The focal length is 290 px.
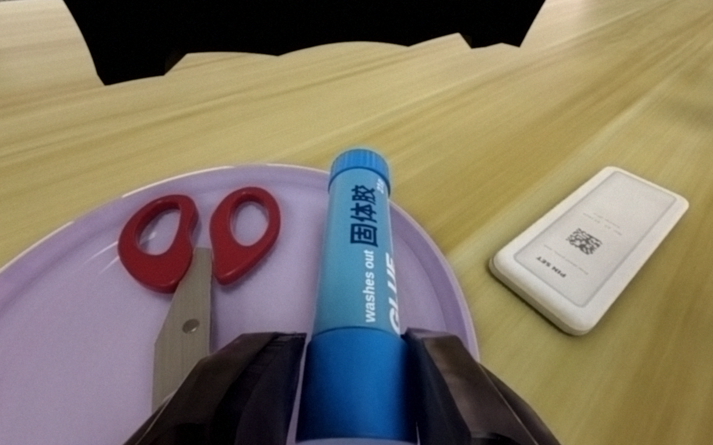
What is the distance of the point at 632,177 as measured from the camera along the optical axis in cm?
18.3

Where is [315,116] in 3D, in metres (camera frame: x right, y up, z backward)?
(-0.036, 0.095, -0.261)

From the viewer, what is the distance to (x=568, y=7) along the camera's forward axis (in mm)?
574

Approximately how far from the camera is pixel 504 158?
0.219 m

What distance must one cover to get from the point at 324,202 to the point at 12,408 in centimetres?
14.4

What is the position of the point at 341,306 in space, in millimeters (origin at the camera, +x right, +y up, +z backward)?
(-4, -21, -72)

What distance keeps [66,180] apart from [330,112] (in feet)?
0.650

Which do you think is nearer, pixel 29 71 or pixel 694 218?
pixel 694 218

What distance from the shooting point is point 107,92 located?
0.958 ft

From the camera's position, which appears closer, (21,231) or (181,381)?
(181,381)

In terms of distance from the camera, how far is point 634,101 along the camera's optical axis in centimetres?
28.7

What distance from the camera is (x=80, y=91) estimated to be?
0.966 feet

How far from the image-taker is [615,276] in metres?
0.132

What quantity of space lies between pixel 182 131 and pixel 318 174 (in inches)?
5.88

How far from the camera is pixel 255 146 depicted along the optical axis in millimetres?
228

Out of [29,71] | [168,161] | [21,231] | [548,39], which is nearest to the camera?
[21,231]

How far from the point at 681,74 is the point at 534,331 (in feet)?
1.400
